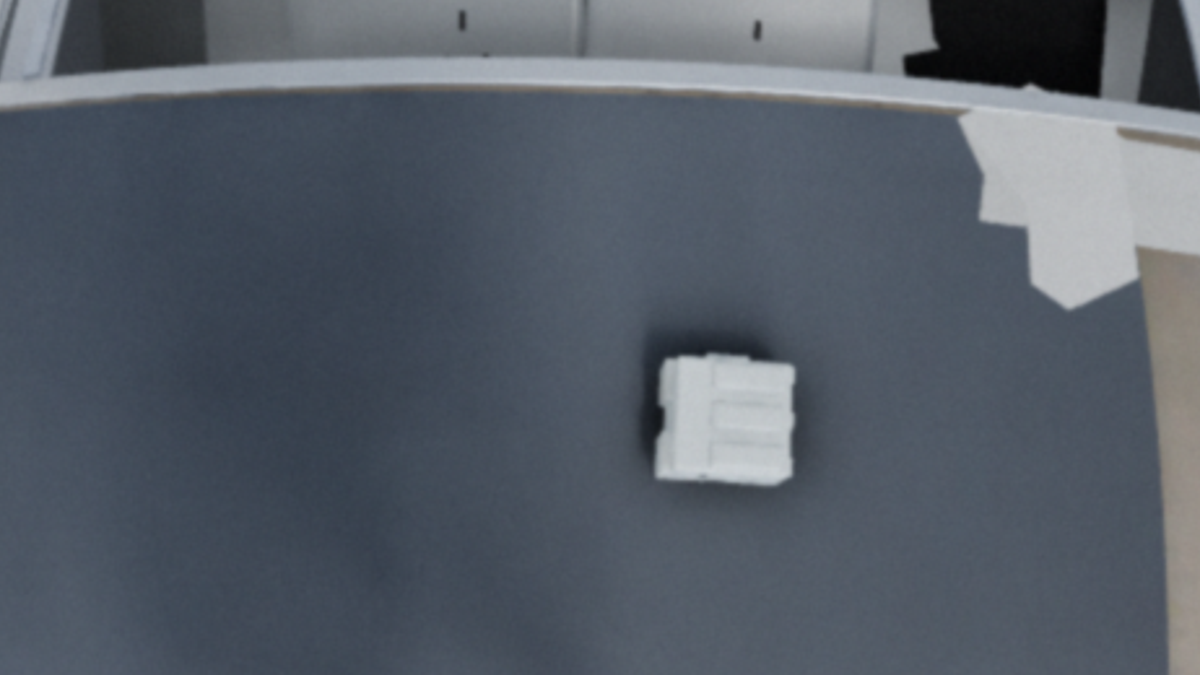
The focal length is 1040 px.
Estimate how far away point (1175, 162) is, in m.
0.229
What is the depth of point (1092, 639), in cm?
20.5
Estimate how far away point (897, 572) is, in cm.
20.5
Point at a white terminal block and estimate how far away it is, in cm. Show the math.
Pixel: (731, 408)
Opposite edges: (664, 415), (794, 422)
Size in the image = √((794 − 664)² + (422 − 415)²) = 130 px
Physical size ≈ 2.5 cm
Distance from the camera = focal length × physical size / size in the image = 1040 × 2.5 / 130 = 20.0 cm
